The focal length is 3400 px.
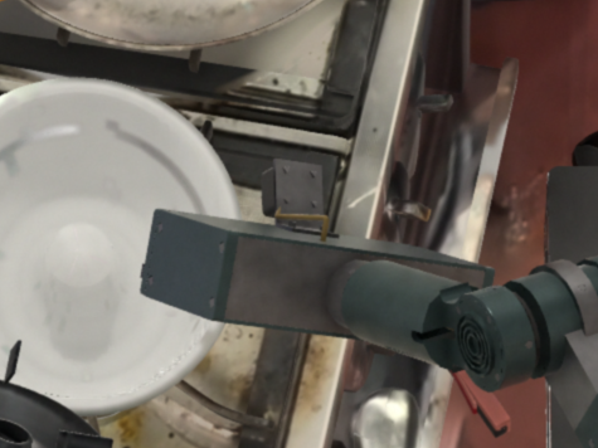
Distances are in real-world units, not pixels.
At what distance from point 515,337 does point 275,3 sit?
458 mm

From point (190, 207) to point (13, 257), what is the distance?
10.3cm

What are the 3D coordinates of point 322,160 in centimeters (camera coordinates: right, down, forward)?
(1.3, -3.6, 190.6)

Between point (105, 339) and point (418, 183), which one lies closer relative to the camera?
point (105, 339)

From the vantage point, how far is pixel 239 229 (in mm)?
1632

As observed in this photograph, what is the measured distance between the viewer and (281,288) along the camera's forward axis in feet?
5.34

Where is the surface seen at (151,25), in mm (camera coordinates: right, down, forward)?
(-83, -112, 1918)

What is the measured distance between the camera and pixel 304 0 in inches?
75.32

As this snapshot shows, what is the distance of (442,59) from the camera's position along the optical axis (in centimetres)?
244.5

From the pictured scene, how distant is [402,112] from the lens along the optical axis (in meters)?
1.94

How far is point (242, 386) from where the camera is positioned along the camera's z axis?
187.7 cm

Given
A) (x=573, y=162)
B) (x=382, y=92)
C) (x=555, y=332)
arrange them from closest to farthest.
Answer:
(x=555, y=332), (x=382, y=92), (x=573, y=162)

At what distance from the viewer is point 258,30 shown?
1.88 m

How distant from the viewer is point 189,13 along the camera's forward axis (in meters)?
1.92

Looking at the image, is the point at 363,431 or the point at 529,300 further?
the point at 363,431

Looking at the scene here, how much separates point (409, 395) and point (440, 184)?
0.542ft

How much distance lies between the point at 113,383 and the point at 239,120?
19.5 cm
